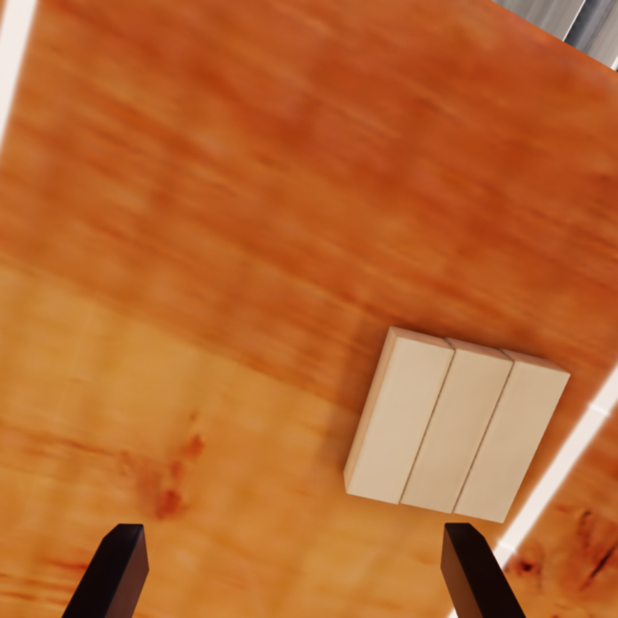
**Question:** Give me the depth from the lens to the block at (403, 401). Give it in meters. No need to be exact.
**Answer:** Roughly 0.16 m.

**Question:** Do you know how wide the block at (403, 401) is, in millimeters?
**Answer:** roughly 27 mm

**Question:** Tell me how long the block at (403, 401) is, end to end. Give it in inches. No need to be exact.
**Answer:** around 3 in

